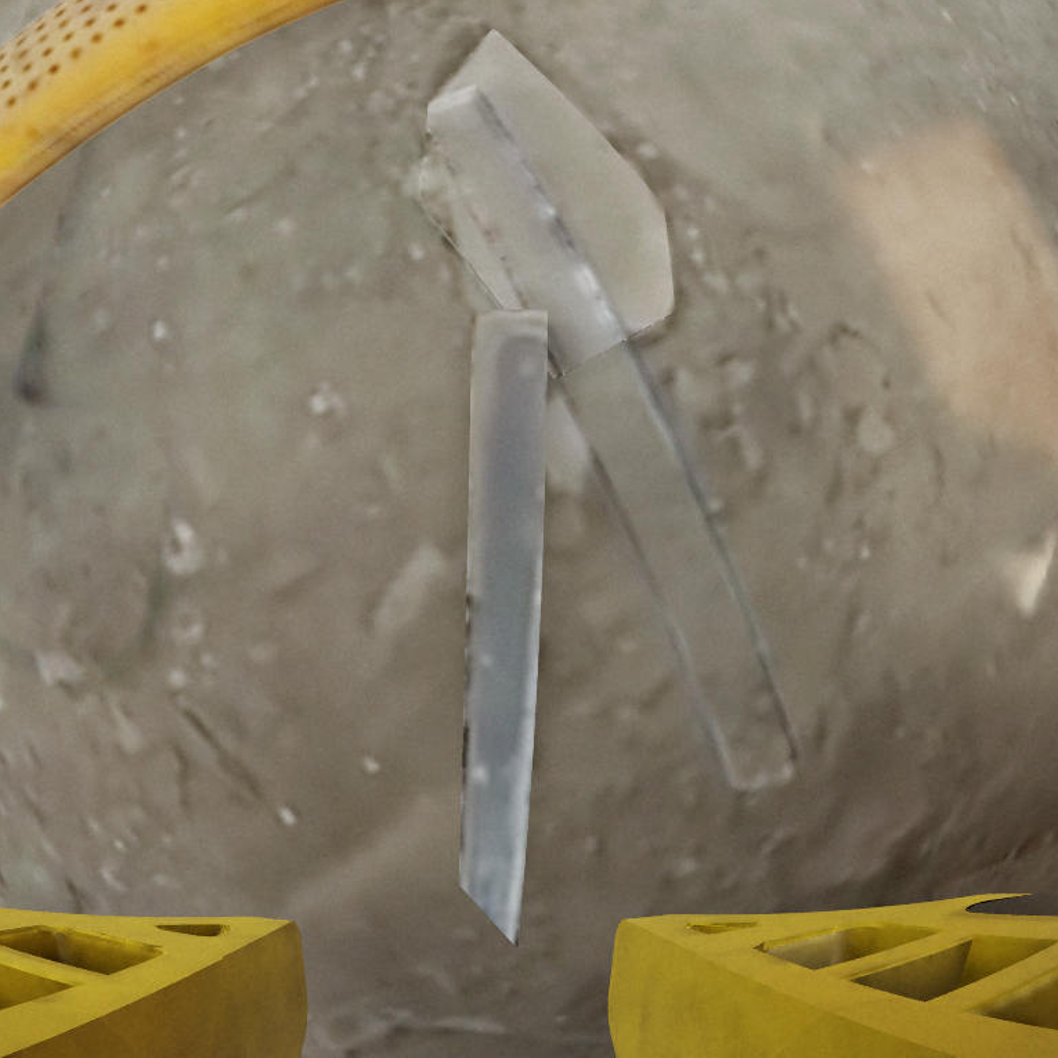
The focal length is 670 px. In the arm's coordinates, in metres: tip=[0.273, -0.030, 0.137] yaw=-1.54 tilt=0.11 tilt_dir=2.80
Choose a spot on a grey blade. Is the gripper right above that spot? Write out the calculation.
Grey blade: pixel (506, 530)
Going straight down, the gripper lands at: (467, 789)
Offset right in the picture ≈ 0.005 m
Offset up in the picture ≈ 0.043 m
Picture right, in the arm's axes = (cos(yaw), sin(yaw)) = (cos(-1.54), sin(-1.54)) = (0.031, -1.000)
Picture up, in the arm's axes = (-sin(yaw), cos(yaw)) = (1.000, 0.031)
Move = offset right * picture right + offset up * picture up = 0.005 * (0.031, -1.000) + 0.043 * (1.000, 0.031) = (0.043, -0.004) m
Target = tip + move = (0.273, -0.030) + (0.043, -0.004) = (0.316, -0.034) m
Distance to move = sqrt(0.043^2 + (-0.004)^2) = 0.043 m
Lined up (within 0.02 m)? 0.043 >= 0.02, so no
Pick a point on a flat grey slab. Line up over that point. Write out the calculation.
Flat grey slab: pixel (495, 192)
Going straight down, the gripper lands at: (467, 789)
Offset right in the picture ≈ 0.004 m
Offset up in the picture ≈ 0.098 m
Picture right, in the arm's axes = (cos(yaw), sin(yaw)) = (cos(-1.54), sin(-1.54)) = (0.031, -1.000)
Picture up, in the arm's axes = (-sin(yaw), cos(yaw)) = (1.000, 0.031)
Move = offset right * picture right + offset up * picture up = 0.004 * (0.031, -1.000) + 0.098 * (1.000, 0.031) = (0.098, -0.001) m
Target = tip + move = (0.273, -0.030) + (0.098, -0.001) = (0.371, -0.031) m
Distance to move = sqrt(0.098^2 + (-0.001)^2) = 0.098 m
Lined up already (within 0.02 m)? 0.098 >= 0.02, so no
